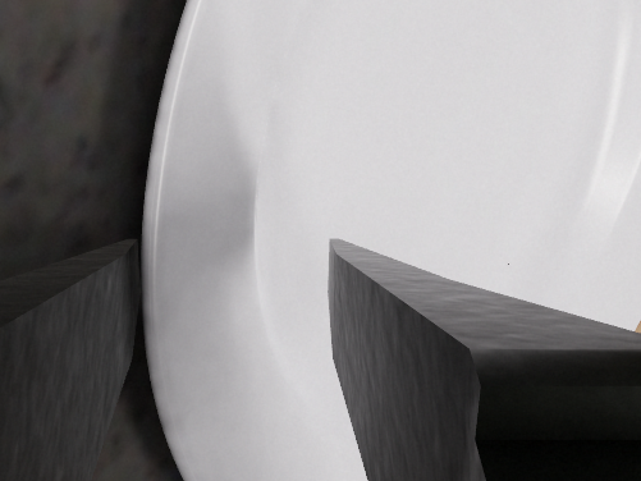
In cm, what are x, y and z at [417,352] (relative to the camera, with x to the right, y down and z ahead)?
(1.1, 1.2, 12.5)

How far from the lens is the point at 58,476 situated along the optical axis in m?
0.14

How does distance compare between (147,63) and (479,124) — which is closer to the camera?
(147,63)

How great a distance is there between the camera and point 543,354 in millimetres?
106

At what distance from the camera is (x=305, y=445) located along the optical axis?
0.22 metres

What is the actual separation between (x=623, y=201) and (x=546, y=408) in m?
0.21

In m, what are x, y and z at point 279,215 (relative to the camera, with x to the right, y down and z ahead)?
(-0.008, -0.005, 0.213)

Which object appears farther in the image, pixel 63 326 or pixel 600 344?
pixel 63 326

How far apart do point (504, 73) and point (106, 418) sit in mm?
137

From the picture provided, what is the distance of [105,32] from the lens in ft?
0.56

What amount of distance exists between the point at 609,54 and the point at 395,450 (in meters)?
0.18

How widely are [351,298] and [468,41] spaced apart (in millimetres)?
102

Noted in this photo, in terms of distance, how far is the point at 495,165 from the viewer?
0.873 ft

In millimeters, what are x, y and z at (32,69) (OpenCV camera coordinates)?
(-43, -25, 164)

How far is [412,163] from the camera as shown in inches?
9.45

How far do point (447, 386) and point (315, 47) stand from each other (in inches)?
4.09

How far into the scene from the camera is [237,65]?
0.561 ft

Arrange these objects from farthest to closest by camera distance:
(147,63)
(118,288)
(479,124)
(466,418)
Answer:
(479,124)
(147,63)
(118,288)
(466,418)

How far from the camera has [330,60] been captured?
0.687 feet

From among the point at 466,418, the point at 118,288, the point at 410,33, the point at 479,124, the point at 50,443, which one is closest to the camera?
the point at 466,418

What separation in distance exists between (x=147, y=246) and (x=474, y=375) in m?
0.07

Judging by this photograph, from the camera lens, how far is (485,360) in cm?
10.5

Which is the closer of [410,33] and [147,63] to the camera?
[147,63]
